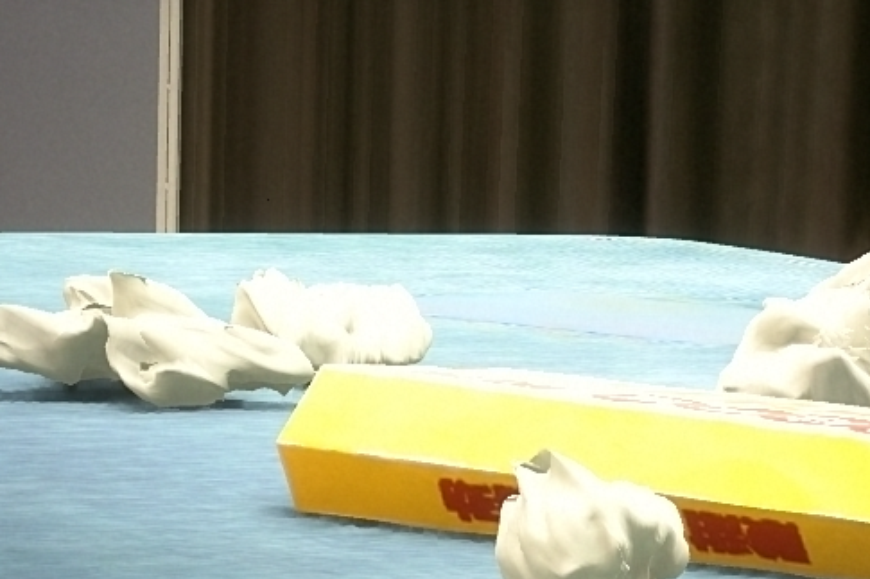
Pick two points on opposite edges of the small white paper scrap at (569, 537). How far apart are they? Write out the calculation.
Actual span ≈ 3.1 cm
Opposite edges: (500, 511), (676, 578)
Span in the image = √((676 - 500)² + (578 - 511)²) = 188 px
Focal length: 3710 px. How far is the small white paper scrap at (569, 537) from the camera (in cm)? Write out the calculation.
Depth = focal length × actual span / span in the image = 3710 × 3.1 / 188 = 61.2 cm
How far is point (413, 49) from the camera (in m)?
1.76
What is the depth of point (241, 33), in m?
1.80
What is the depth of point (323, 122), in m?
1.78
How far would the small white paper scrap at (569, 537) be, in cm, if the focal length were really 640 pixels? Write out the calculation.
Depth = focal length × actual span / span in the image = 640 × 3.1 / 188 = 10.6 cm
